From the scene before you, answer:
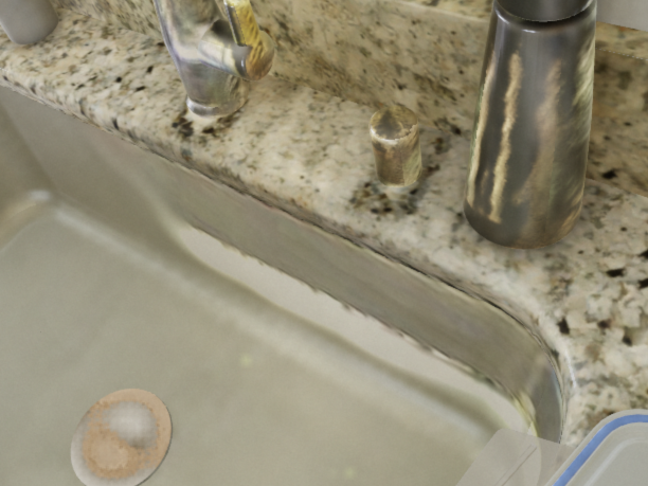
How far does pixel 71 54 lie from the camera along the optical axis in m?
0.666

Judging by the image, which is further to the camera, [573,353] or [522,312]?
[522,312]

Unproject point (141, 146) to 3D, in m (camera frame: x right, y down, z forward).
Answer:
(-0.170, -0.089, 0.601)

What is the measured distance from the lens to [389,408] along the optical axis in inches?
24.82

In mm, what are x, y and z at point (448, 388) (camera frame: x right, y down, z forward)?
(109, 128, 577)

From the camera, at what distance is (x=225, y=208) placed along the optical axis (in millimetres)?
587

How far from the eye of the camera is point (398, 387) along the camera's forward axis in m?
0.627

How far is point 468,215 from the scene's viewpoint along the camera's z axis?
1.476ft

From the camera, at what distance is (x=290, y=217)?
1.728 feet

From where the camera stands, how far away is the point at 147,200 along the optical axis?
2.254 ft

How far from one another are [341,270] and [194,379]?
0.247m

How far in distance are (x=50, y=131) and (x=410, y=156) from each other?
1.466 ft

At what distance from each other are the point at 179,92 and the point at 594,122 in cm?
35.6

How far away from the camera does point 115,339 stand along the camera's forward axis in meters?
0.737

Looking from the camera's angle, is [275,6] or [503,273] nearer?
[503,273]

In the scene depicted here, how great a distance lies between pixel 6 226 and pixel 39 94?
27.8cm
